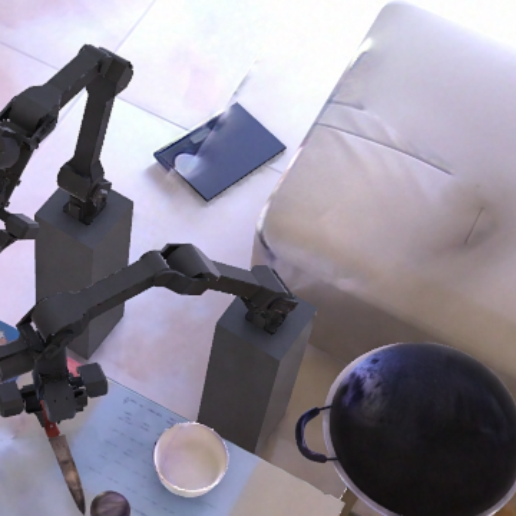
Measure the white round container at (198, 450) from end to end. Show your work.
Real span ≈ 12.7 cm
Edge pixels: (152, 460), (227, 460)
Span in pixels = 227 − 152 = 75 px
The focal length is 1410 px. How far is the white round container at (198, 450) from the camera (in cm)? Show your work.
Distance from the camera = focal length × real span / span in pixels = 1410 × 12.7 / 75 = 238.8 cm
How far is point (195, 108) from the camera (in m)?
3.480
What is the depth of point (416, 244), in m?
2.773
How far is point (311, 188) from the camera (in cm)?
285.7
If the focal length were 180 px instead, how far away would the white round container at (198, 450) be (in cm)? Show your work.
Distance from the camera = focal length × real span / span in pixels = 180 × 12.7 / 75 = 30.5 cm
